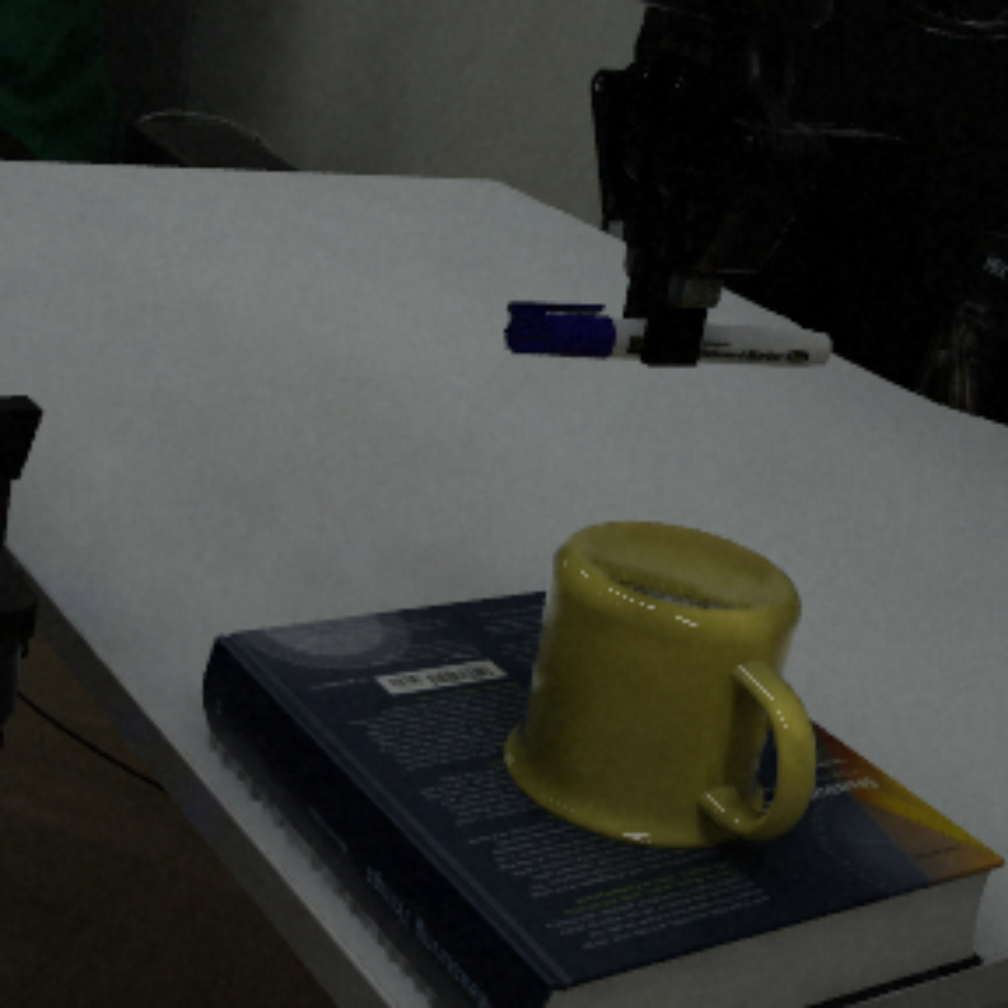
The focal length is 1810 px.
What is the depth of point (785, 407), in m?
1.30
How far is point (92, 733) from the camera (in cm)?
212.3
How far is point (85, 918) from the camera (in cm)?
179.0
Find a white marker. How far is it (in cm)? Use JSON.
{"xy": [817, 351], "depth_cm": 68.4}
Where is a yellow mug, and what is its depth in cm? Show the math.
Location: (600, 736)
Endpoints: (637, 846), (719, 535)
Apparent size = sqrt((719 - 637)^2 + (846 - 535)^2) = 322 px
Real size ≈ 11.9 cm
Distance = focal length * real size / apparent size = 1810 * 11.9 / 322 = 66.9 cm
